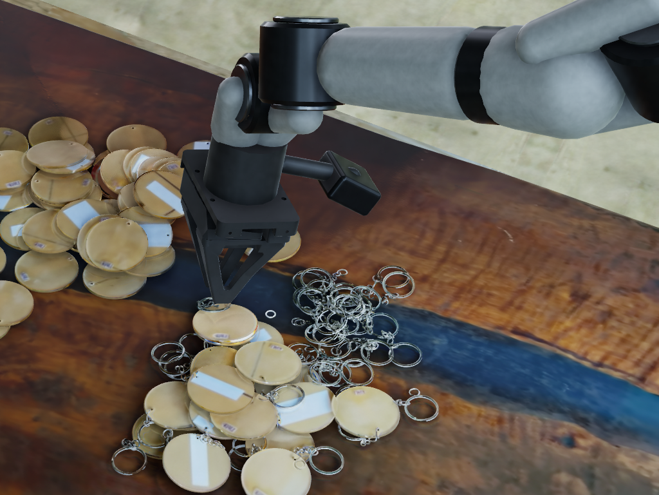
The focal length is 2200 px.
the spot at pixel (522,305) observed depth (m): 1.8
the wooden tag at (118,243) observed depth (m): 1.8
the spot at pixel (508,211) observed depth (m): 1.8
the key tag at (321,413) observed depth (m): 1.6
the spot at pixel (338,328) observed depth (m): 1.7
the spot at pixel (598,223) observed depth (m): 1.8
